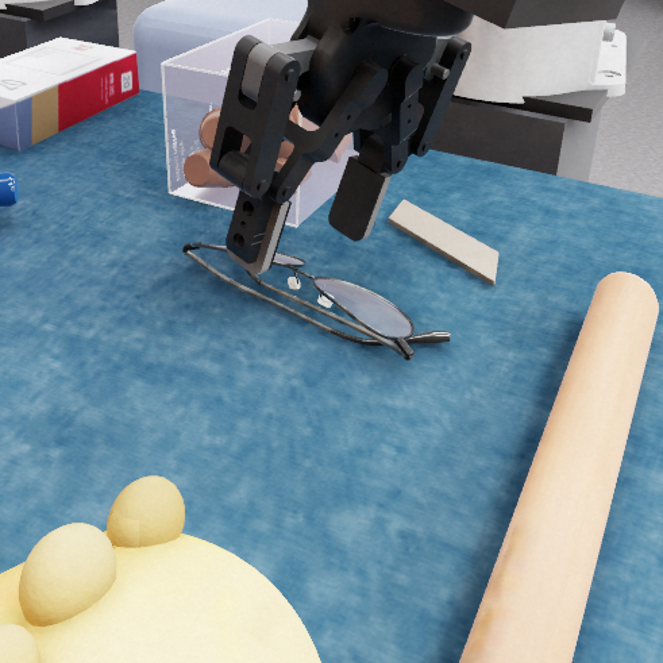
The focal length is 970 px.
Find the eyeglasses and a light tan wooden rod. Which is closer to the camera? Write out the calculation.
Eyeglasses: pixel (355, 300), depth ≈ 43.0 cm
Light tan wooden rod: pixel (532, 619), depth ≈ 26.9 cm
Comparison: 26.9 < 43.0
Answer: light tan wooden rod
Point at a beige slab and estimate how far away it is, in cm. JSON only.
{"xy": [413, 224], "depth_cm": 52.9}
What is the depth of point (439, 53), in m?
0.447
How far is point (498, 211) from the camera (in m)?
0.554
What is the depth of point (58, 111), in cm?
65.0
